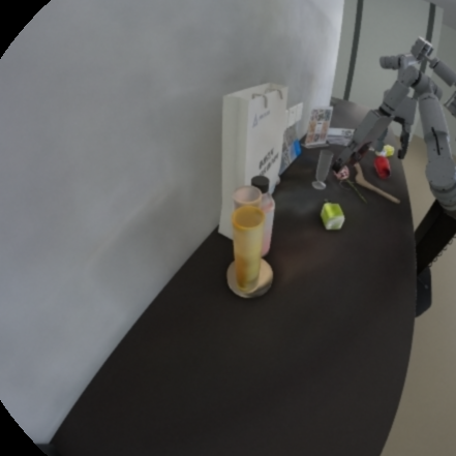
I'm wondering how far the pinkish tube vase at (249,199) is from the amber tube vase at (254,219).
[A] 1.2 cm [B] 5.8 cm [C] 2.6 cm [D] 12.6 cm
Answer:
B
From the display stand at (322,126), how far is the green square bottle at (331,215)?
[A] 34.8 cm [B] 62.7 cm
Answer:
B
Can the hand, opened 10 cm, get around the amber tube vase at (254,219)?
[A] No [B] Yes
Answer:
B
